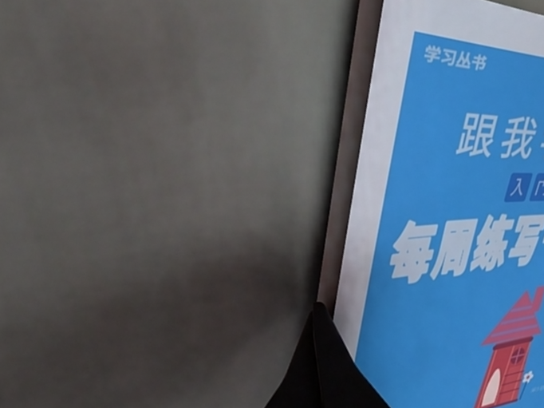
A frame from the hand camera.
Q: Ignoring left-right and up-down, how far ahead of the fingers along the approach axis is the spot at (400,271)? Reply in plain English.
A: I'd say 0.007 meters.
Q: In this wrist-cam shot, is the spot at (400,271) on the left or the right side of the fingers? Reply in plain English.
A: Right, no doubt.
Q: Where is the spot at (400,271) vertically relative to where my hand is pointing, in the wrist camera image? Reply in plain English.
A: 0.014 meters up relative to the gripper axis.
